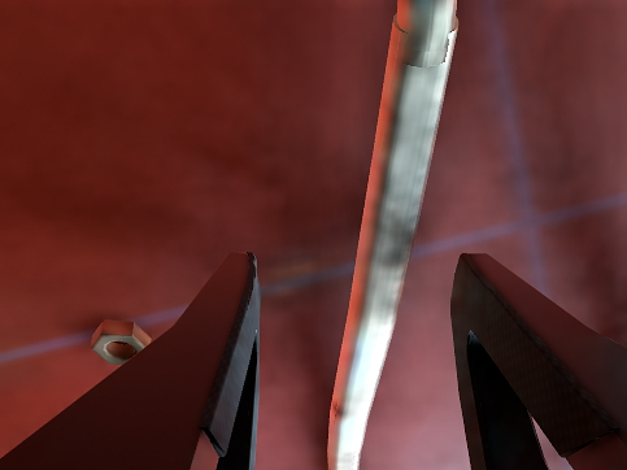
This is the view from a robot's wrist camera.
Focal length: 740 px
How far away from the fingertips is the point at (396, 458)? 8.3 cm
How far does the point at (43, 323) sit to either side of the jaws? left by 6.3 cm
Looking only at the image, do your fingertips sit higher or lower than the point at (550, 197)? lower
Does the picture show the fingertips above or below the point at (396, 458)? above
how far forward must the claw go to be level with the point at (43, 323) 1.0 cm
